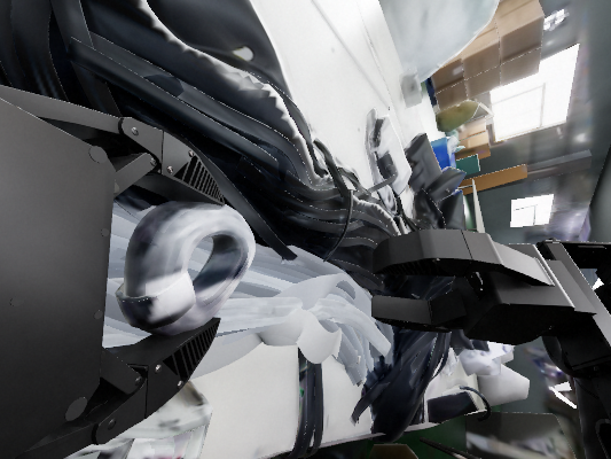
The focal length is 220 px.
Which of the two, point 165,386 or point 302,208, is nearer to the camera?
point 165,386

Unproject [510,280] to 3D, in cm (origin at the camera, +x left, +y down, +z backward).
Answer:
(-15.1, 3.8, -16.6)

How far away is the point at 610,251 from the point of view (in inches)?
7.67

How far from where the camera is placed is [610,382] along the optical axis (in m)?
0.15

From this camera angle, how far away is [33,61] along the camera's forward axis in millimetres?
163

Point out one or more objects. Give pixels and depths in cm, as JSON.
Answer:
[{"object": "translucent grey strips", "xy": [248, 311], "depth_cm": 29.3}, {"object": "strap roll", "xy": [162, 286], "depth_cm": 11.6}, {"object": "white packaging", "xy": [383, 144], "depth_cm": 81.7}]

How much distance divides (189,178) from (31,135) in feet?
0.25

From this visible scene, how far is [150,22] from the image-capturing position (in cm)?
22.1

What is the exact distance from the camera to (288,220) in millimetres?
344

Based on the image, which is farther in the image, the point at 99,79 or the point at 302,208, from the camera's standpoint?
the point at 302,208

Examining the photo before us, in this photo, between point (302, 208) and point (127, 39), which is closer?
point (127, 39)

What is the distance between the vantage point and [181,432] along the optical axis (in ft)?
0.65

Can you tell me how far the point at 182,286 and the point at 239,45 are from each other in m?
0.34

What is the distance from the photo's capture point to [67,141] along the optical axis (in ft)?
0.18

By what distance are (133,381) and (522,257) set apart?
24.5 cm

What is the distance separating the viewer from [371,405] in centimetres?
63.5

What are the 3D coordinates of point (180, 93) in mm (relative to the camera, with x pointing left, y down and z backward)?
(134, -145, -225)

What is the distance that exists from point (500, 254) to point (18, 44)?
39.0 cm
